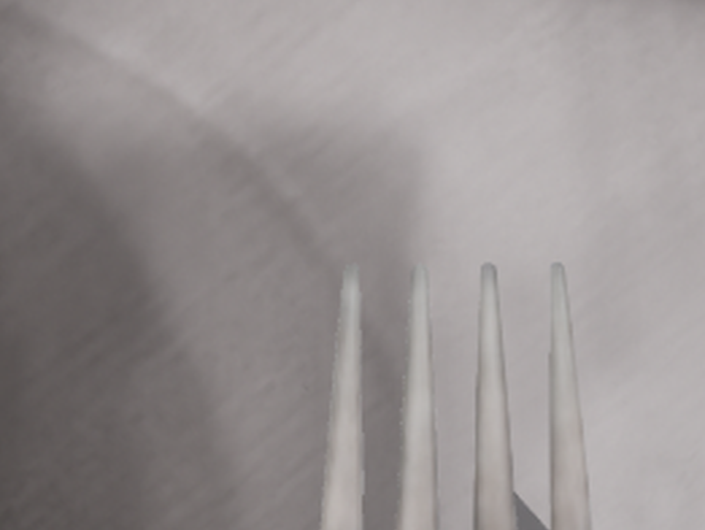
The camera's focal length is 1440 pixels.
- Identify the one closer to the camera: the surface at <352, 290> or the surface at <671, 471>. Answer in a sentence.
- Of the two, the surface at <352, 290> and the surface at <671, 471>, the one nearest the camera is the surface at <352, 290>.
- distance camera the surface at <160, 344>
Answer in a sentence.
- Measured from the camera, the surface at <160, 344> is 176mm away.
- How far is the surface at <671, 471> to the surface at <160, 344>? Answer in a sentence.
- Measured point to point, the surface at <671, 471> and the surface at <160, 344> are 64mm apart.
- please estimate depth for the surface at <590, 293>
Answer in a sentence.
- From the viewpoint of this photo, the surface at <590, 293> is 174mm away.
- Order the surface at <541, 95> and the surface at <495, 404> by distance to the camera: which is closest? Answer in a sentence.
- Of the surface at <541, 95> and the surface at <495, 404>, the one in front from the camera's view is the surface at <495, 404>.
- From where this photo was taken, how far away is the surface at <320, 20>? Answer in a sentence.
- The depth of the surface at <320, 20> is 173mm.
